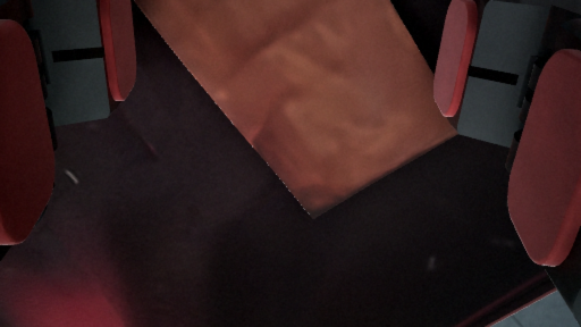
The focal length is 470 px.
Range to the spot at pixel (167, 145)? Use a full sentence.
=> From the viewpoint of this photo, the spot at pixel (167, 145) is 7.6in away.
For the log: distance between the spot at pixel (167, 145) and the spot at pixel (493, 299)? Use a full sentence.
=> The 3D distance between the spot at pixel (167, 145) and the spot at pixel (493, 299) comes to 6.7in.
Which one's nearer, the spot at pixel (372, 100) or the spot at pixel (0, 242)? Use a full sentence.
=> For the spot at pixel (372, 100) versus the spot at pixel (0, 242), closer to the camera is the spot at pixel (0, 242).
